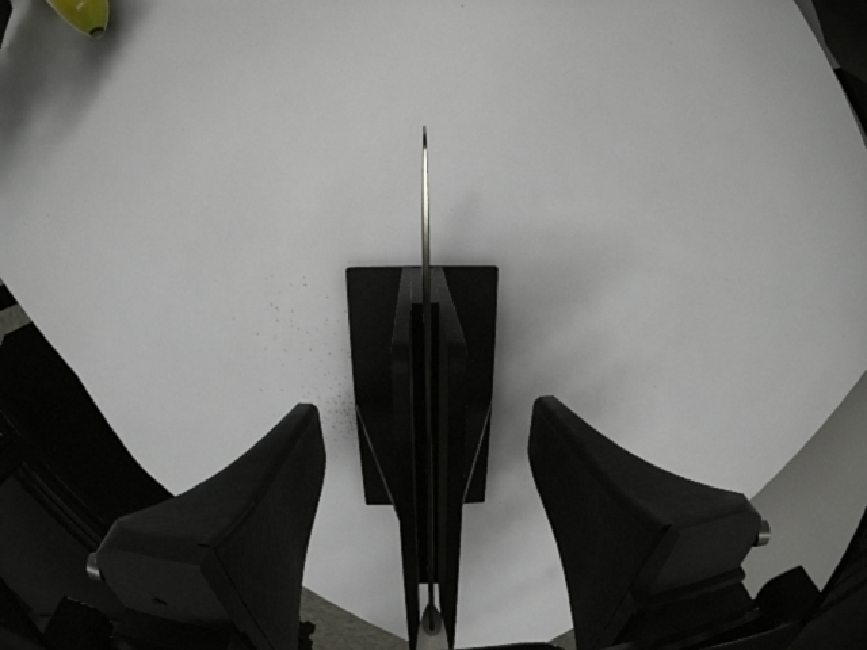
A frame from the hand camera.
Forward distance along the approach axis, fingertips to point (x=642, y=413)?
Counting only the direction the gripper points, point (x=642, y=413) is ahead of the jaw tips by 0.111 m.
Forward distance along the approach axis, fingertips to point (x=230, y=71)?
Counting only the direction the gripper points, point (x=230, y=71) is ahead of the jaw tips by 0.128 m.
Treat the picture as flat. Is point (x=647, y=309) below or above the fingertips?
In the picture, point (x=647, y=309) is above the fingertips.
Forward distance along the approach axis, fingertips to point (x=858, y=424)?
Counting only the direction the gripper points, point (x=858, y=424) is ahead of the jaw tips by 0.086 m.
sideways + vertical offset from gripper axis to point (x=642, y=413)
The sideways and vertical offset from the gripper's axis to point (x=642, y=413) is 0.147 m to the right and 0.081 m down.
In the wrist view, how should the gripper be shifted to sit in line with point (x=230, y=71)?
To center point (x=230, y=71) on the tool axis, the gripper moves 0.101 m to the left and 0.129 m up.
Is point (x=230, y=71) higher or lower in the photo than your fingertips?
In the photo, point (x=230, y=71) appears higher than the fingertips.
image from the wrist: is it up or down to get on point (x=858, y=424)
To point right at point (x=858, y=424), the image-frame shift for the gripper is down.
